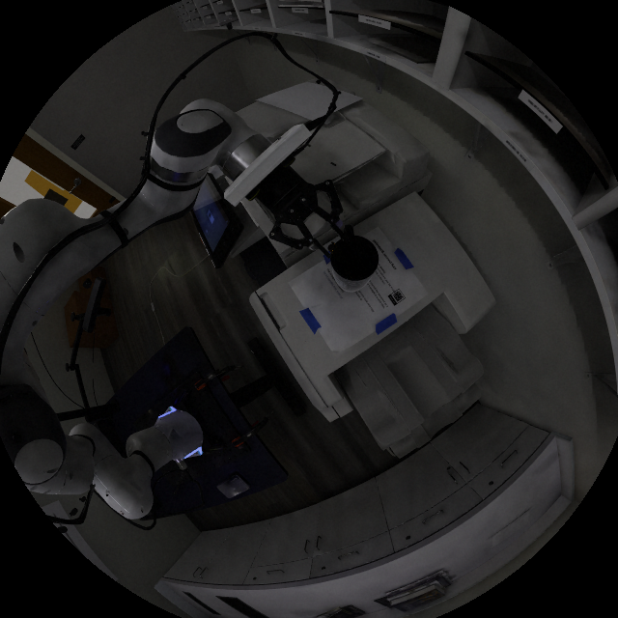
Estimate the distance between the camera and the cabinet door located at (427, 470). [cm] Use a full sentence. The scene depth at the cabinet door located at (427, 470) is 99.6 cm.
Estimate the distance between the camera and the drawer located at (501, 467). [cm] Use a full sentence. The scene depth at the drawer located at (501, 467) is 61.2 cm.
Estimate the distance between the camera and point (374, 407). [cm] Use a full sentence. The scene depth at point (374, 407) is 54.9 cm.
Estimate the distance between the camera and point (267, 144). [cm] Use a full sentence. The scene depth at point (267, 144) is 27.8 cm.
